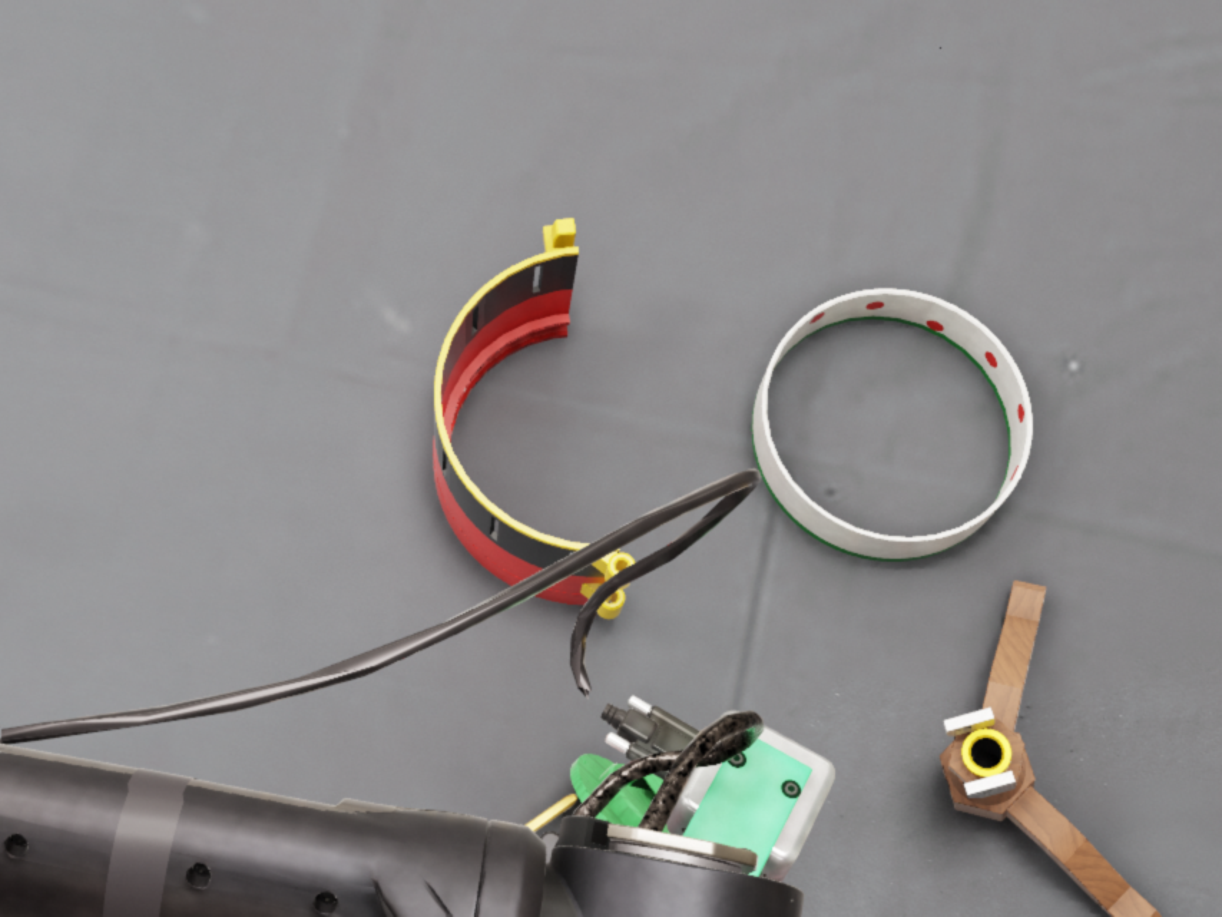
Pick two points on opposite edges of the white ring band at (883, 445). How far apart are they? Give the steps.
Physical span ≈ 13.4 cm
Opposite edges: (839, 550), (945, 302)
Span in the image = √((945 - 839)² + (550 - 302)²) = 270 px
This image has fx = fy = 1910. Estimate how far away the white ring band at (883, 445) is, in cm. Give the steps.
Distance from the camera = focal length × physical span / span in the image = 1910 × 13.4 / 270 = 94.8 cm
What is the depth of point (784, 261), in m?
0.958
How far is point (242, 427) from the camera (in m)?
0.919
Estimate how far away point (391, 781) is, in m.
0.863
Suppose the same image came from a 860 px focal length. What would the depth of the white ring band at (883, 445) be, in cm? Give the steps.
Distance from the camera = focal length × physical span / span in the image = 860 × 13.4 / 270 = 42.7 cm
